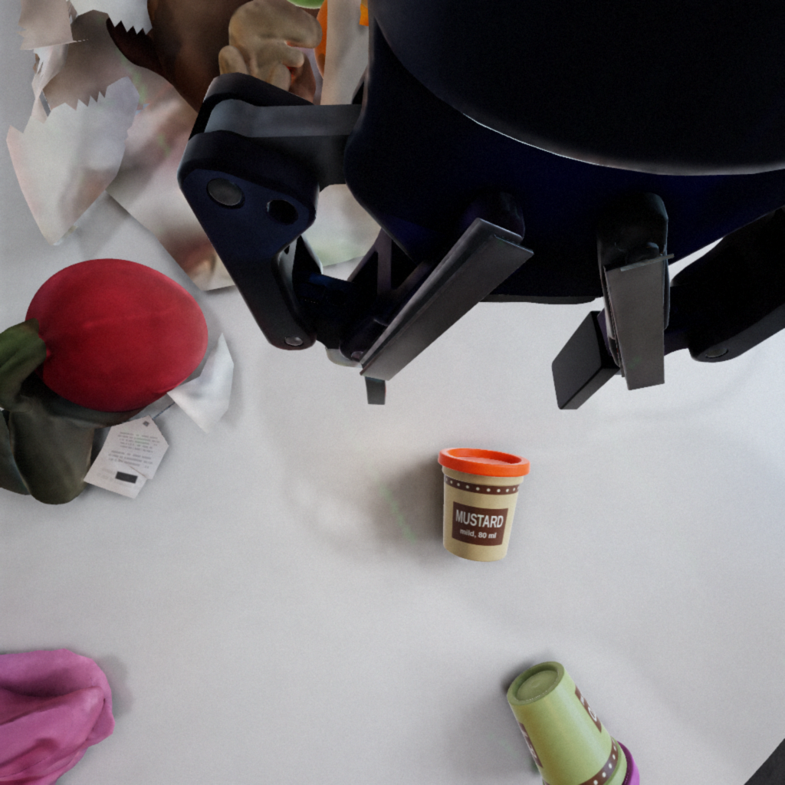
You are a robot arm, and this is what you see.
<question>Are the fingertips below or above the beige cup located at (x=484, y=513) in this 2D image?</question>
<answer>Above.</answer>
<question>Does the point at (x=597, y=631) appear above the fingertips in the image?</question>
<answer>No.</answer>
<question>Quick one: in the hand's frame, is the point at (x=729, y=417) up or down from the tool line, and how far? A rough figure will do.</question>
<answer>Up: 3 cm.</answer>
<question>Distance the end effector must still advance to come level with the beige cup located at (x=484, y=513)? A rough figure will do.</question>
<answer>7 cm.</answer>
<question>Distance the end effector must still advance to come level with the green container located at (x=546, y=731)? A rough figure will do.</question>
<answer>11 cm.</answer>
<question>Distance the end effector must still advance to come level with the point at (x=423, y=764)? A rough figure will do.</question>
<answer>16 cm.</answer>
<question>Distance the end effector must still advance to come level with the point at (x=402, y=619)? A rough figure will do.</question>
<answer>13 cm.</answer>
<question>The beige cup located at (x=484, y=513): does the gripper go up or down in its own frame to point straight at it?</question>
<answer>Down.</answer>
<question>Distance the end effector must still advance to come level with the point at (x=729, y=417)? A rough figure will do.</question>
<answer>10 cm.</answer>
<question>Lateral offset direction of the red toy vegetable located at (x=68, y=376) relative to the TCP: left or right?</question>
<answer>Left.</answer>
